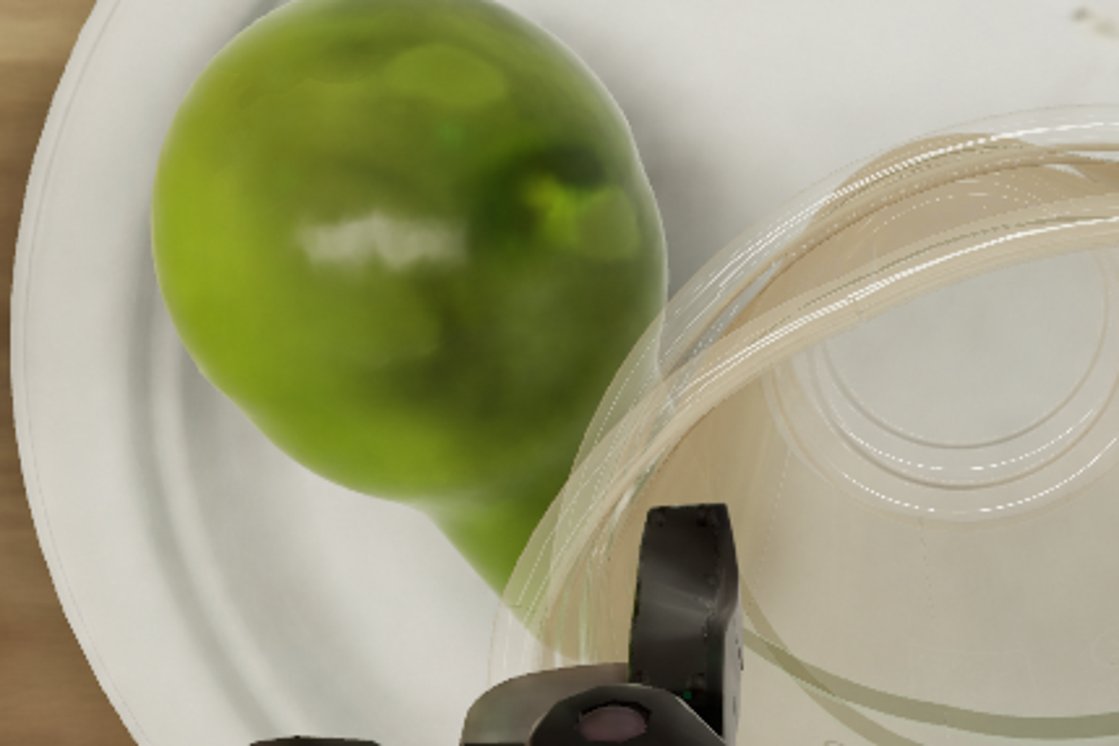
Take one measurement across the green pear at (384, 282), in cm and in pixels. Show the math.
Physical size ≈ 5.9 cm
Edge pixels: (276, 445), (552, 34)
Apparent size = √((552 − 276)² + (445 − 34)²) = 495 px
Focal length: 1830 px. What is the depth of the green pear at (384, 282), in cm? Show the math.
Depth = focal length × physical size / apparent size = 1830 × 5.9 / 495 = 21.8 cm
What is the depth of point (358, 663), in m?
0.291
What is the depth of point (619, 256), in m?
0.220
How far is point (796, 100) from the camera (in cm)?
25.9
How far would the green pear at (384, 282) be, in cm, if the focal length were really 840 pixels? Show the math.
Depth = focal length × physical size / apparent size = 840 × 5.9 / 495 = 10.0 cm
